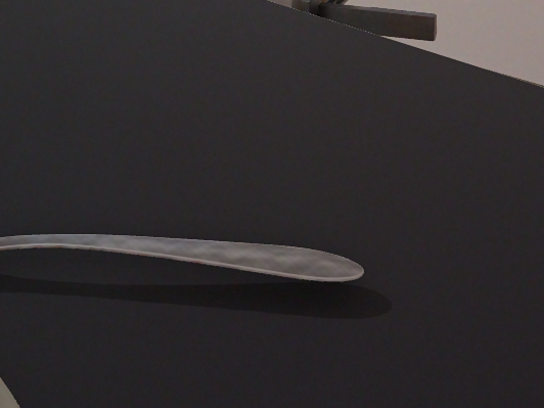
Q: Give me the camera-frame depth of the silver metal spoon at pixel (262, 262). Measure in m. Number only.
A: 0.443
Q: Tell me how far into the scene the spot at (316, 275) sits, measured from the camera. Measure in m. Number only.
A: 0.445
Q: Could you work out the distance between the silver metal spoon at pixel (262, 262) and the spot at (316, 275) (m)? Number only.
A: 0.020
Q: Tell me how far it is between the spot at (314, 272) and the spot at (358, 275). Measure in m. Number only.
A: 0.017
